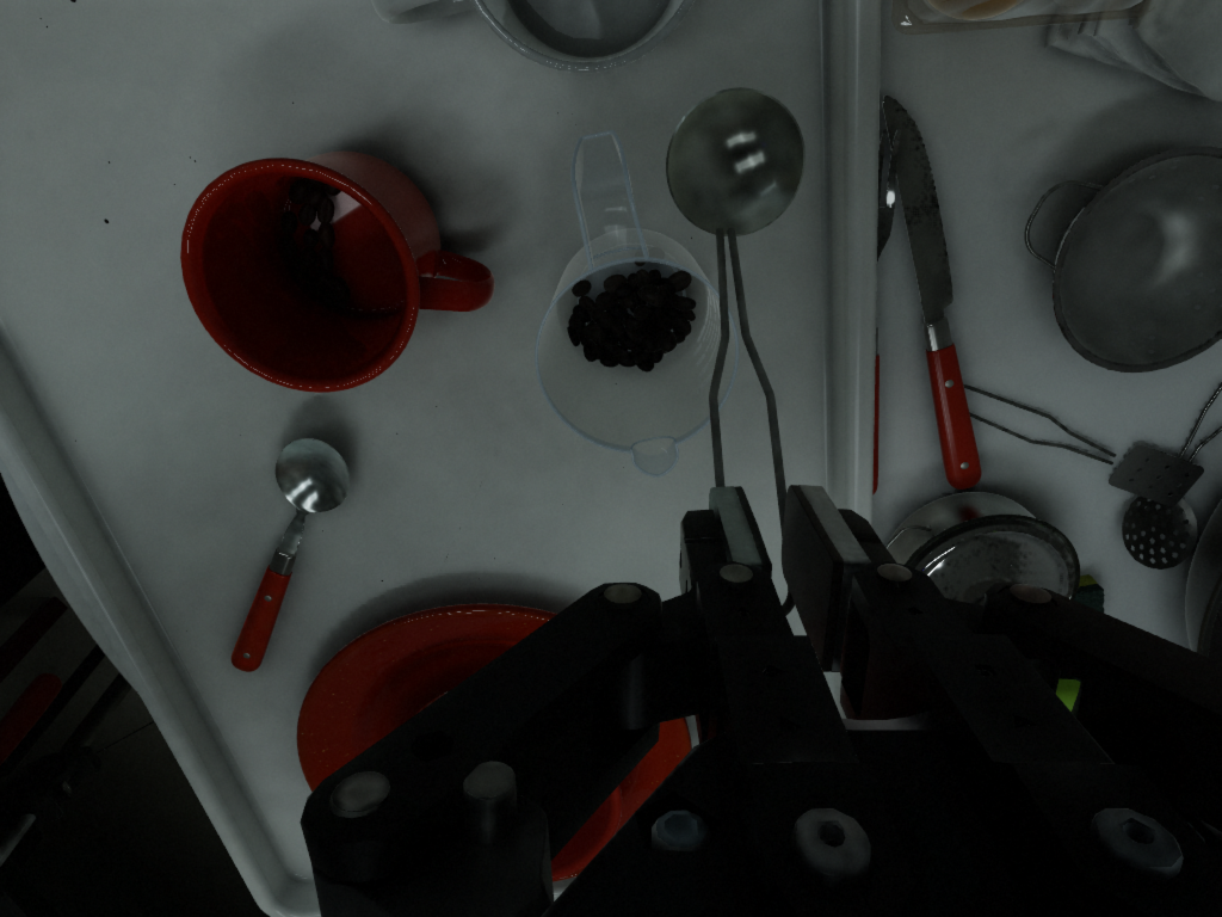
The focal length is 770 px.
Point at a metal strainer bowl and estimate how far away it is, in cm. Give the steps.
Pixel: (1124, 295)
Edges: (1122, 172), (1122, 372)
Apparent size = 372 - 172 = 200 px
True size ≈ 9.1 cm
Depth = focal length · true size / apparent size = 770 · 9.1 / 200 = 35.0 cm
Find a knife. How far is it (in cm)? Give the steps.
Pixel: (927, 215)
Edges: (902, 106), (967, 488)
Apparent size = √((967 - 902)² + (488 - 106)²) = 387 px
True size ≈ 20.1 cm
Depth = focal length · true size / apparent size = 770 · 20.1 / 387 = 40.0 cm
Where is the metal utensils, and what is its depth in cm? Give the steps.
Pixel: (1166, 475)
Edges: (1122, 463), (1190, 488)
Apparent size = √((1190 - 1122)² + (488 - 463)²) = 72 px
True size ≈ 4.2 cm
Depth = focal length · true size / apparent size = 770 · 4.2 / 72 = 44.9 cm
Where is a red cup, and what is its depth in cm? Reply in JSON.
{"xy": [387, 252], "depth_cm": 37.1}
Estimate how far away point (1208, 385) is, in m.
0.413
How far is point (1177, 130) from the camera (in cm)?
35.4
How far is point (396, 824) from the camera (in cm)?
7.7
